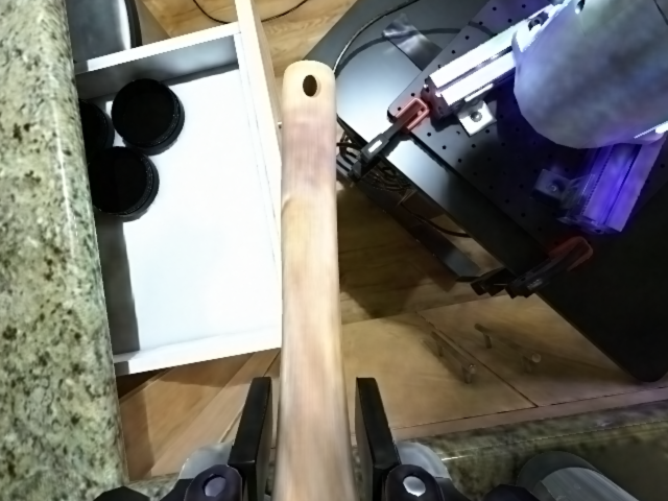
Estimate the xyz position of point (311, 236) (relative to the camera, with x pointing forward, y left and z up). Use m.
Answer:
(0.123, 0.009, 0.006)

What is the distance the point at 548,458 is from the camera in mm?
289

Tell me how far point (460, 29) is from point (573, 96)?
7.70 inches

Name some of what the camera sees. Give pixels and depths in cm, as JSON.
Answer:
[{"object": "wooden utensil", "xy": [312, 279], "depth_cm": 11.5}, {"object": "black lid", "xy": [145, 104], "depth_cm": 43.7}]

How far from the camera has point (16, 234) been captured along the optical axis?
31.3cm

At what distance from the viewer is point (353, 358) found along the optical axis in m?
0.703

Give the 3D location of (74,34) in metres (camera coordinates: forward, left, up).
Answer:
(0.525, 0.472, 0.392)

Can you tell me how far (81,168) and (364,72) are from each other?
0.368 metres

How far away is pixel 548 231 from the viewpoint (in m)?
0.407

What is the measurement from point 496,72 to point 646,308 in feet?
1.099

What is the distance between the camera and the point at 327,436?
0.302ft

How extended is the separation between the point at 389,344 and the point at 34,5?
79.3 centimetres

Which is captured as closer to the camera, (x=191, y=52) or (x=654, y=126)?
(x=654, y=126)

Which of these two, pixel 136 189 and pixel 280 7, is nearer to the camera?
pixel 136 189

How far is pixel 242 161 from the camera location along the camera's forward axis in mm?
437

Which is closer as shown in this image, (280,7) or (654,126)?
(654,126)

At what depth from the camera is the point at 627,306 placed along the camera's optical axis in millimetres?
418

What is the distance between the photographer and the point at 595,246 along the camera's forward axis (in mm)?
406
